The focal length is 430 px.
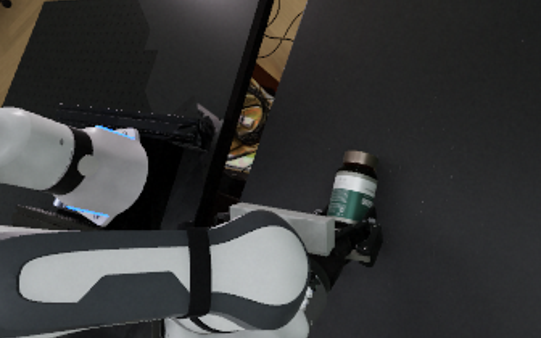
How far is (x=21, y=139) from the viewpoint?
25.32 inches

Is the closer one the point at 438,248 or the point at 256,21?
the point at 438,248

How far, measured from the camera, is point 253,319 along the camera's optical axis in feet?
1.13

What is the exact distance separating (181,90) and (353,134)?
401mm

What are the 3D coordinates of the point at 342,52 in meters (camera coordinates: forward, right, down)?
(0.772, 0.132, -0.214)

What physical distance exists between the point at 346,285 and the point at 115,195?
1.394ft

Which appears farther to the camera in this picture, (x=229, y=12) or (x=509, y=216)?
(x=229, y=12)

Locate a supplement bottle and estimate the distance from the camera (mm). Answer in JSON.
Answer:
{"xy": [348, 190], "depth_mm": 618}

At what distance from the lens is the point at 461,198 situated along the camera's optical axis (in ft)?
1.99

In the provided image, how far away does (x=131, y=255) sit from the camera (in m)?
0.31

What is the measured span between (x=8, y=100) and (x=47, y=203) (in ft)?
1.28

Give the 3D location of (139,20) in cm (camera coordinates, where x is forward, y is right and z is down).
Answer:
(106.2, -31.1, -35.9)

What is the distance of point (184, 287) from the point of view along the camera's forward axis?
1.041 feet

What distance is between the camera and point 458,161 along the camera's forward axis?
620 millimetres

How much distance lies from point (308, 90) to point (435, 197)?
305mm

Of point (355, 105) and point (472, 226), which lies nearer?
point (472, 226)

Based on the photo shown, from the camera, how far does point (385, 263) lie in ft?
2.10

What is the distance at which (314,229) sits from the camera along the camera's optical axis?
1.530 ft
